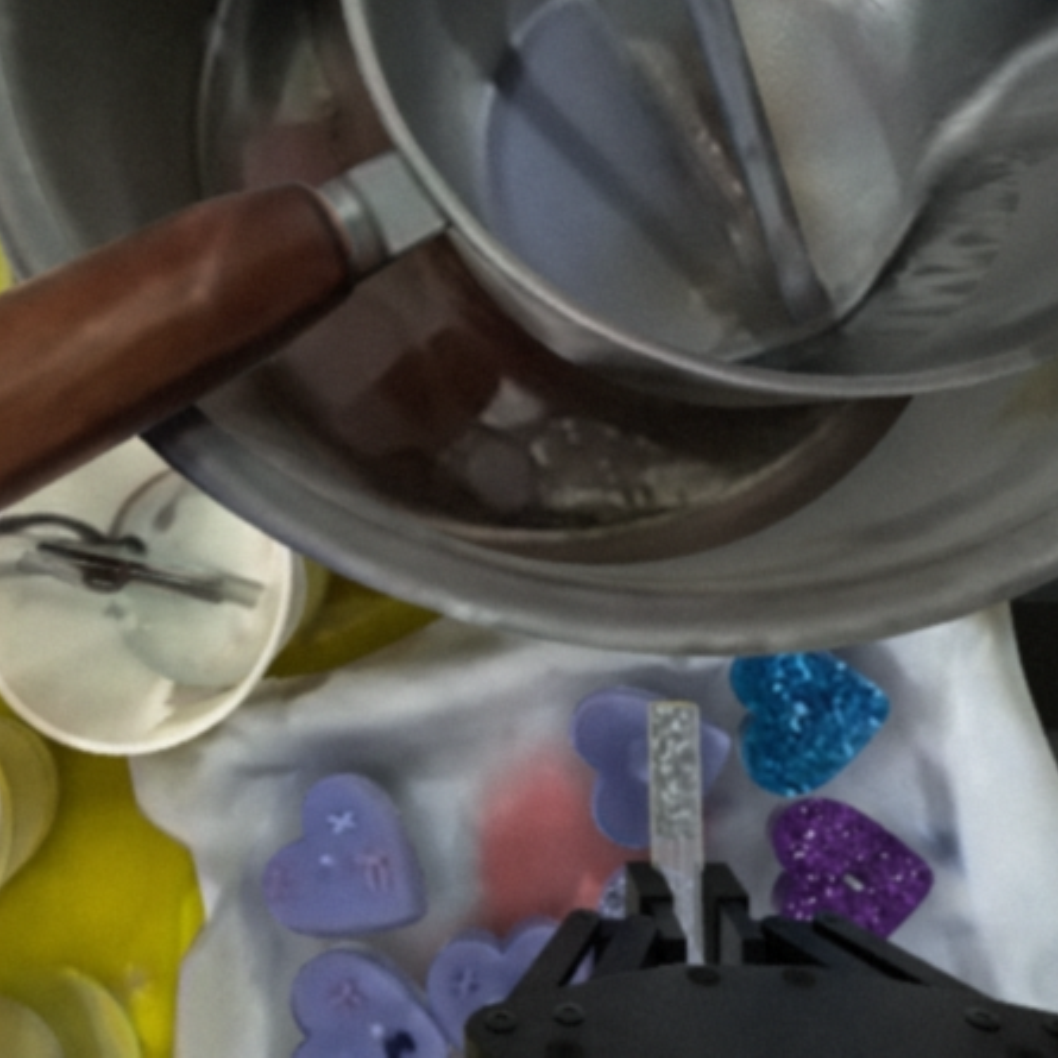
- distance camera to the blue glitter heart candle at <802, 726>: 205 mm
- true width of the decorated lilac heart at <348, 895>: 36 mm
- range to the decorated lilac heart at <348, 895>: 201 mm
